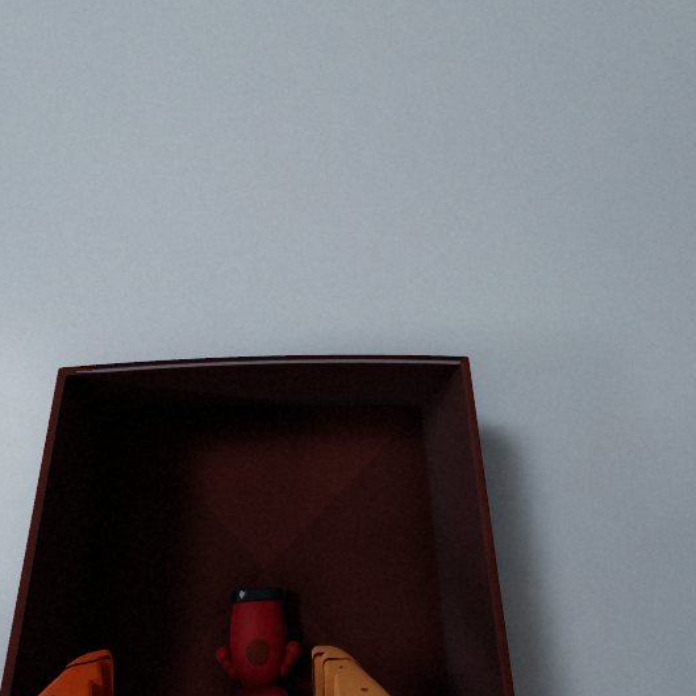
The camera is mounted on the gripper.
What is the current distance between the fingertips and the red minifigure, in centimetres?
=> The distance separating the red minifigure from the fingertips is 3.3cm.
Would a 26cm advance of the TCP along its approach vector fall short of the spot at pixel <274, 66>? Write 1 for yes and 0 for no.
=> 0
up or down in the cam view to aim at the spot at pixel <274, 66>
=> In the camera picture, the vertical way to aim at the spot at pixel <274, 66> is up.
